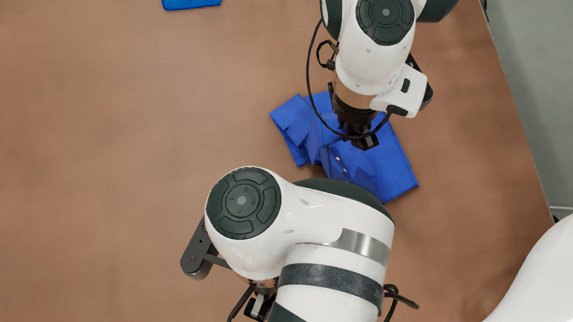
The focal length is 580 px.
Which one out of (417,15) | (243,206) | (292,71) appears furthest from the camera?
(292,71)

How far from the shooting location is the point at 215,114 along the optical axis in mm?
1296

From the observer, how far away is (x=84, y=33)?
55.64 inches

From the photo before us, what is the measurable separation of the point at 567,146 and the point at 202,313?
1.45 m

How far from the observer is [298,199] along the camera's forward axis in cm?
51.5

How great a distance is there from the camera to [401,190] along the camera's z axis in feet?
3.87

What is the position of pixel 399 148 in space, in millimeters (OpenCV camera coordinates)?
(237, -25, 1217)

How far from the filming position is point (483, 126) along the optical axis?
1.23m

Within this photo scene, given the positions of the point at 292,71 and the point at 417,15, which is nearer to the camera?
the point at 417,15

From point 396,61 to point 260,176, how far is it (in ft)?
0.91

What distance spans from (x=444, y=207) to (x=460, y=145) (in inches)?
5.71

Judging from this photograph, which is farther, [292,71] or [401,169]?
[292,71]

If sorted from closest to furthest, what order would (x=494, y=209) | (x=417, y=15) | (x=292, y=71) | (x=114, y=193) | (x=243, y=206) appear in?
(x=243, y=206) → (x=417, y=15) → (x=494, y=209) → (x=114, y=193) → (x=292, y=71)

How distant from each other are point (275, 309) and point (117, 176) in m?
0.82

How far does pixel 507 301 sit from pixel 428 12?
428 millimetres

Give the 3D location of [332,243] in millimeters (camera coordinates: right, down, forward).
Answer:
(41, 74, 518)

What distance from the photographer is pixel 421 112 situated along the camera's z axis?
4.120 ft

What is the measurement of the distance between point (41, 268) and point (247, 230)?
33.71 inches

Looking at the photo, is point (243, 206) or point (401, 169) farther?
point (401, 169)

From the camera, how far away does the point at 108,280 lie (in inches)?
46.07

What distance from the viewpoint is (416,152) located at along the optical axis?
122.1 centimetres

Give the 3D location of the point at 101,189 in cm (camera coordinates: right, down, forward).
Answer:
(-40.0, 6.1, 125.0)

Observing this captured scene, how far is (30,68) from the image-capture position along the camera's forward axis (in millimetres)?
1387
